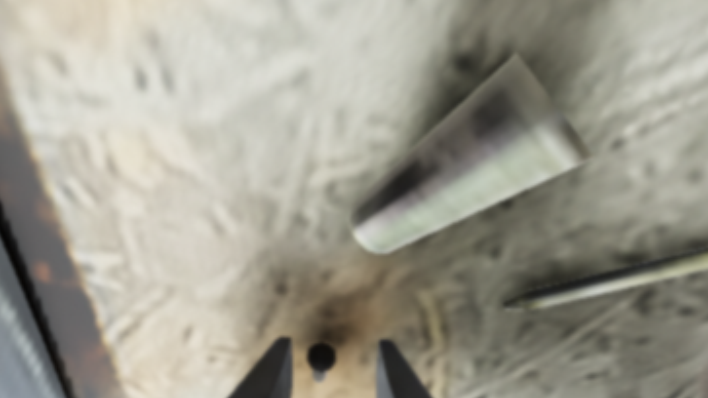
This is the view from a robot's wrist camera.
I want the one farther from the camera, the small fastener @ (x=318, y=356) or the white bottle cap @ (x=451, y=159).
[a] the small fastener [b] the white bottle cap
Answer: a
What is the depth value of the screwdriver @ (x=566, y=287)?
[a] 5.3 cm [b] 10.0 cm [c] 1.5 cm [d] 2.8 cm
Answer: b
